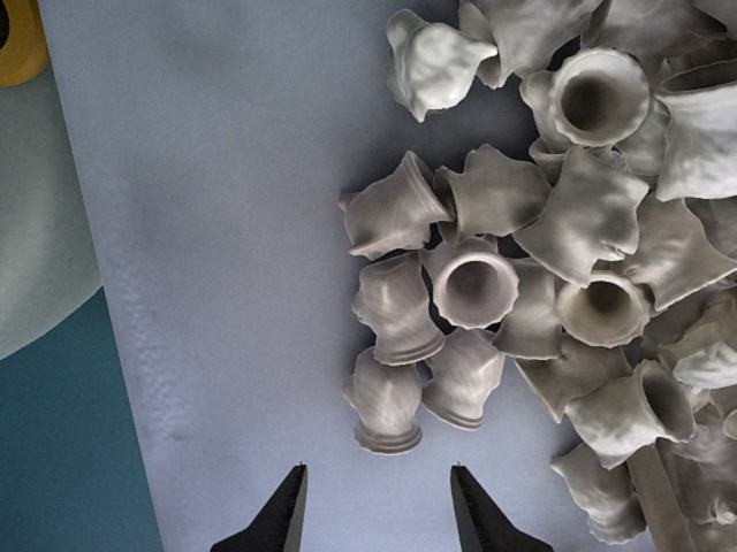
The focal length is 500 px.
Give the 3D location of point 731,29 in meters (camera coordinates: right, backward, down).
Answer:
(0.086, -0.120, -0.059)

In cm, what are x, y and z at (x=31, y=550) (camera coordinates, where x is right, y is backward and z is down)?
(-53.0, -79.1, 43.2)

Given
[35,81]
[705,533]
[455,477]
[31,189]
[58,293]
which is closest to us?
[455,477]

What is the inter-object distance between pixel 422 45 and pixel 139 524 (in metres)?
0.866

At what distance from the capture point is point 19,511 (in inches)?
30.03

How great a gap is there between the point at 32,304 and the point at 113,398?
0.358 m

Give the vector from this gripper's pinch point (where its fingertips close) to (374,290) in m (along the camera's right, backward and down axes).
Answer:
(0.000, -0.026, -0.046)

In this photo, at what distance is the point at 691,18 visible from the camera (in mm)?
125

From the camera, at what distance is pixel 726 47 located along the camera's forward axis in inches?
5.14

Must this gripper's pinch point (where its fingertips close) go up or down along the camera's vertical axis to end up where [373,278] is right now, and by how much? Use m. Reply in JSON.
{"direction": "up", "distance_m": 0.050}

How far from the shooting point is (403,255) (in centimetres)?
16.9

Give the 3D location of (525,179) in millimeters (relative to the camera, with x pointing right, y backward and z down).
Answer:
(46, -146, -28)

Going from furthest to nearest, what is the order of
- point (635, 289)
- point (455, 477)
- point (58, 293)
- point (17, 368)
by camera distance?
point (17, 368), point (58, 293), point (635, 289), point (455, 477)

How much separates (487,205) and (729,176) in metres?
0.059

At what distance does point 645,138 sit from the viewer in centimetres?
13.9

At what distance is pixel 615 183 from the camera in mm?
127

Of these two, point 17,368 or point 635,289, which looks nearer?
point 635,289

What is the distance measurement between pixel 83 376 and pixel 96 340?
61 mm

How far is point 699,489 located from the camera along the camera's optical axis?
0.603 ft

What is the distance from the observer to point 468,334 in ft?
0.556

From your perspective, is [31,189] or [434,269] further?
[31,189]

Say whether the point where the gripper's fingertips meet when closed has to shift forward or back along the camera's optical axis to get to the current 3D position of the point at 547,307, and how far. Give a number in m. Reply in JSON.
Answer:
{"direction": "forward", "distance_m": 0.028}

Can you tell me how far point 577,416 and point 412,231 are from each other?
8.2 cm

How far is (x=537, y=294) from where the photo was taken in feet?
0.515

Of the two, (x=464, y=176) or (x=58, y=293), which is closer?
(x=464, y=176)

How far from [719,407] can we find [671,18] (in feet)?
0.408

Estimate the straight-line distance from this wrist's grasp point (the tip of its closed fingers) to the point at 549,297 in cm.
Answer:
7.4
